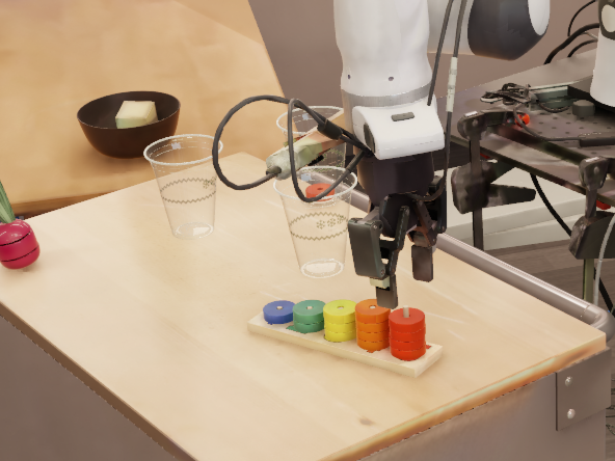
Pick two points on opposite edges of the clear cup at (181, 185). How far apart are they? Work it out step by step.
Actual span ~ 12.9 cm
Edge pixels: (177, 135), (186, 239)
Span in the image = sqrt((186 - 177)**2 + (239 - 135)**2) = 104 px
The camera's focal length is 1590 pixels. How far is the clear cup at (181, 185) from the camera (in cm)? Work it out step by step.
Distance = focal length * actual span / span in the image = 1590 * 12.9 / 104 = 197.2 cm
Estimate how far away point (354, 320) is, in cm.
164.8
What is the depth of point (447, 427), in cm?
156.2
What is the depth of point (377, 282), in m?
1.544
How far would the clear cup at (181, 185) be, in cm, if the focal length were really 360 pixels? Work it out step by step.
Distance = focal length * actual span / span in the image = 360 * 12.9 / 104 = 44.7 cm
